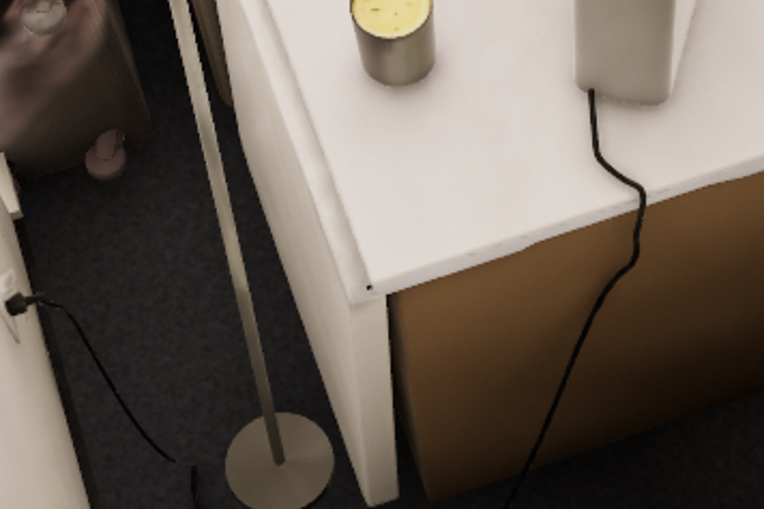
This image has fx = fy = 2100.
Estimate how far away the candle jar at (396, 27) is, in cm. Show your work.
Physical size ≈ 8.7 cm
Edge pixels: (354, 27), (435, 27)
Apparent size = 435 - 354 = 81 px
Distance from the camera = focal length × physical size / apparent size = 2100 × 8.7 / 81 = 225.6 cm
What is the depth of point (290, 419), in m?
2.821
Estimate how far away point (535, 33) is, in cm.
231.6
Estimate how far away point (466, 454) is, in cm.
267.0
